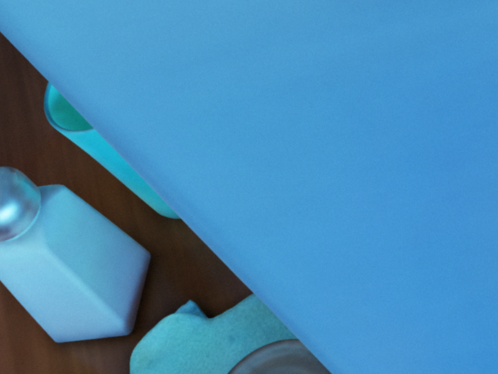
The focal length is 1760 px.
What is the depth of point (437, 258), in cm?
37.4
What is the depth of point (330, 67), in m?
0.330
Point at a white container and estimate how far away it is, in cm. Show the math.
Pixel: (70, 239)
Opposite edges: (29, 313), (117, 226)
Size in pixels = √((117 − 29)² + (313 − 226)²) = 124 px
Physical size ≈ 4.5 cm
Depth = focal length × physical size / size in pixels = 1760 × 4.5 / 124 = 63.9 cm
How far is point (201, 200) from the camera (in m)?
0.347
